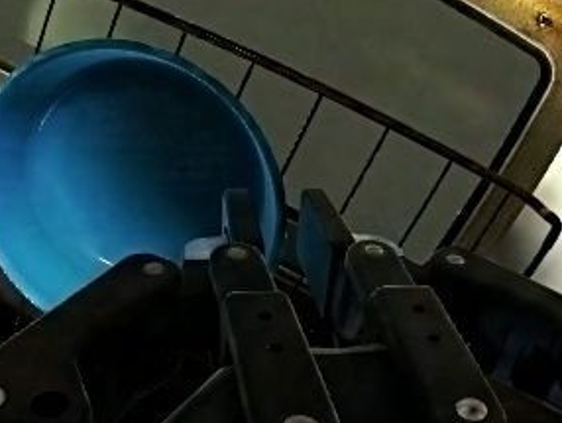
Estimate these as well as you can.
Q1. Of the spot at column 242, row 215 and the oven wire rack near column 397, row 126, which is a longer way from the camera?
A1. The oven wire rack near column 397, row 126, by depth.

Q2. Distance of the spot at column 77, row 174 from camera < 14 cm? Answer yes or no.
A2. No

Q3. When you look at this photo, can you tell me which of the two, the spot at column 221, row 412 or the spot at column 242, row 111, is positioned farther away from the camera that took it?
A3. Looks like the spot at column 242, row 111.

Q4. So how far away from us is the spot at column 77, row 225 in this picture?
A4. The spot at column 77, row 225 sits about 23.2 cm away.

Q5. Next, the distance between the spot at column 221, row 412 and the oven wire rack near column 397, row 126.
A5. That's roughly 14.1 cm.

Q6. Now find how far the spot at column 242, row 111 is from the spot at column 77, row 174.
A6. That's roughly 9.0 cm.

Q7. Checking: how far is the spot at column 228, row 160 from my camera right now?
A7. Maybe 21.5 cm.

